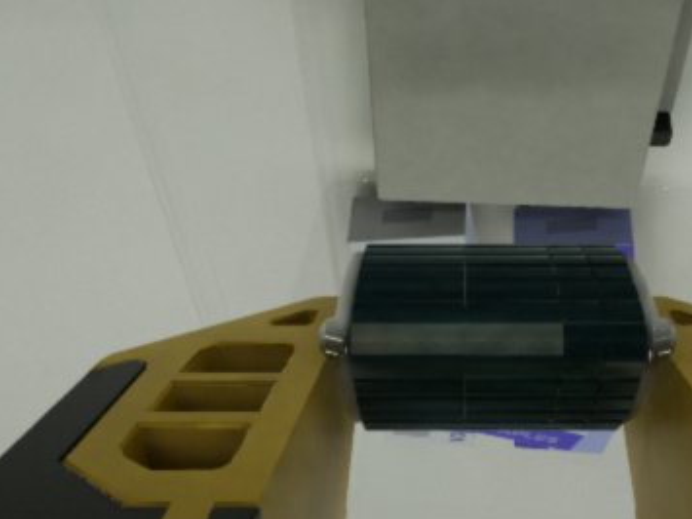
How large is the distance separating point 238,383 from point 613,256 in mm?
50

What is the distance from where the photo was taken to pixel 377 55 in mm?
203

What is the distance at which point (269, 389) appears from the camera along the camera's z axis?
11.5cm

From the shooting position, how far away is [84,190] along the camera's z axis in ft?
0.889

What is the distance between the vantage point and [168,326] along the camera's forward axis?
320 millimetres

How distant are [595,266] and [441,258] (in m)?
0.019

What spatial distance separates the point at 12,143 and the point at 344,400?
157 millimetres

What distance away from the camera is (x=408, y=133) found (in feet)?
0.721

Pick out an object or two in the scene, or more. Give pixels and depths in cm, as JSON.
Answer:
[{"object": "teal stamp", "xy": [486, 319], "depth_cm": 11.9}]

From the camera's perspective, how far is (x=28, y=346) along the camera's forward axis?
336 mm

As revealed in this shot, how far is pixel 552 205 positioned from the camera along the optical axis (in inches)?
9.22

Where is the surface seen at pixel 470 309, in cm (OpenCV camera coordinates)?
(1.4, 0.6, 12.0)

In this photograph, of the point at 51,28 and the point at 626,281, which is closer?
the point at 626,281

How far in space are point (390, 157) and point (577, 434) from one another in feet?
0.350

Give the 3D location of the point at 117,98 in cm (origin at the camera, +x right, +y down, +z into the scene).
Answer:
(-5.1, -3.6, 24.3)

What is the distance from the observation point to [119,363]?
0.121 meters

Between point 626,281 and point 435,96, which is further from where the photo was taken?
point 435,96

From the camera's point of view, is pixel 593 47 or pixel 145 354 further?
pixel 593 47
